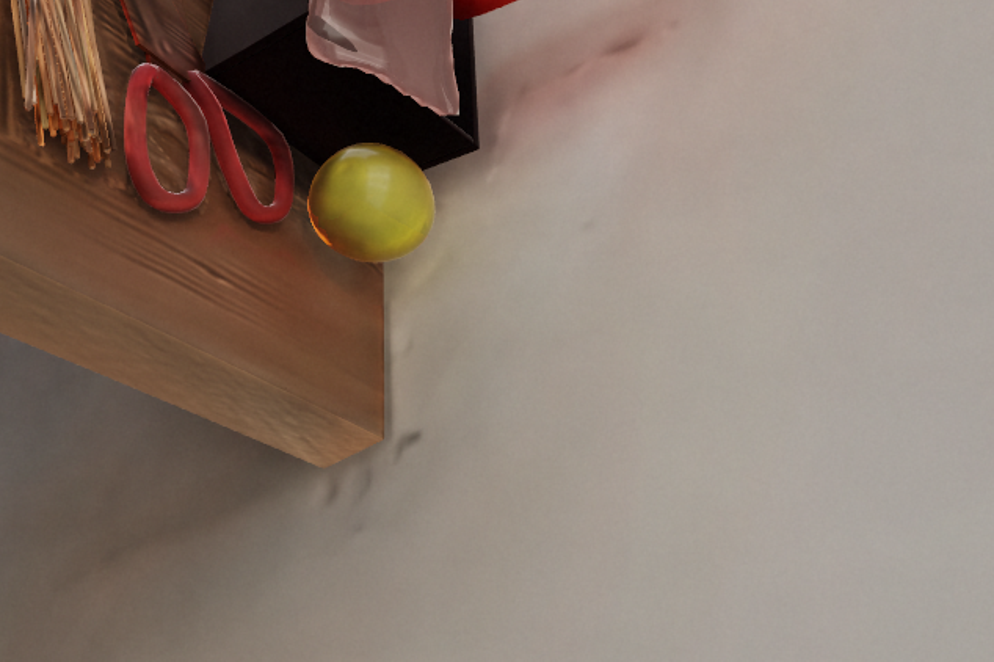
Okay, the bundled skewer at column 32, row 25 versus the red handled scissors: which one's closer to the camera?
The bundled skewer.
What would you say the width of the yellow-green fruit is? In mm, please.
64 mm.
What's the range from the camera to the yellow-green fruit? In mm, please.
414 mm.
